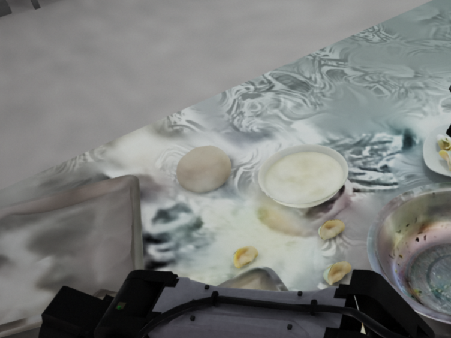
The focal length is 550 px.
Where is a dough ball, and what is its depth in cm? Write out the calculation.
Location: (197, 163)
Edge pixels: (178, 181), (228, 156)
Span in the image = √((228 - 178)² + (181 - 156)²) = 56 px
Real span ≈ 11.8 cm
Depth = focal length · real span / span in the image = 550 · 11.8 / 56 = 115.9 cm
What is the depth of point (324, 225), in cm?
101.1
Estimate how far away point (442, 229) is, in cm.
98.2
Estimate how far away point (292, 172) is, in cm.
112.6
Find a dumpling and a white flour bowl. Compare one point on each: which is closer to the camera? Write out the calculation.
Dumpling: pixel (333, 271), depth ≈ 93.6 cm
White flour bowl: pixel (280, 153), depth ≈ 117.0 cm
Compare the depths: 93.6 < 117.0
Answer: dumpling
